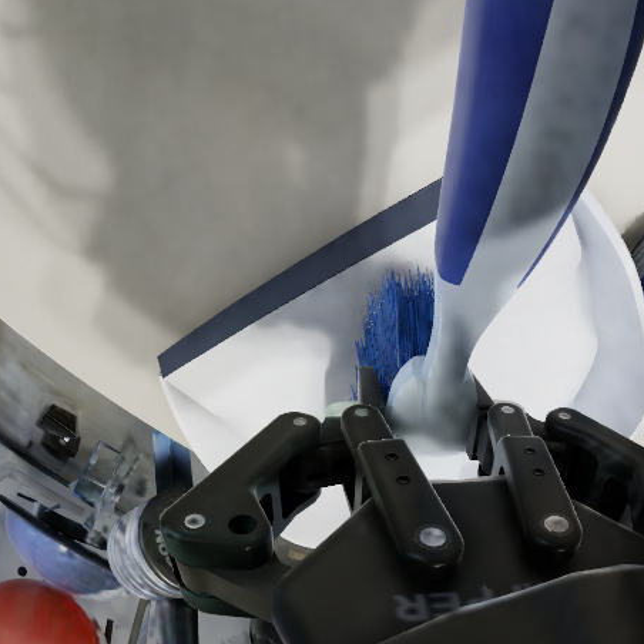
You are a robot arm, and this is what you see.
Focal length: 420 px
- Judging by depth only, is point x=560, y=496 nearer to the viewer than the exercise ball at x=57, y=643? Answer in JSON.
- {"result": true}
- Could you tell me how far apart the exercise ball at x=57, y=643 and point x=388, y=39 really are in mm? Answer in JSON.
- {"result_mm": 1622}
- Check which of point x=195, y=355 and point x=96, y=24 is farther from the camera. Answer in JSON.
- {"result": "point x=195, y=355"}
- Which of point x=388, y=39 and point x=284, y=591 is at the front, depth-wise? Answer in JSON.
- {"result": "point x=284, y=591"}
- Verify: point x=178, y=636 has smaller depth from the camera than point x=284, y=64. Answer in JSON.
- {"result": false}
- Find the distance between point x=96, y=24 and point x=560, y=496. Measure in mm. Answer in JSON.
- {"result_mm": 223}
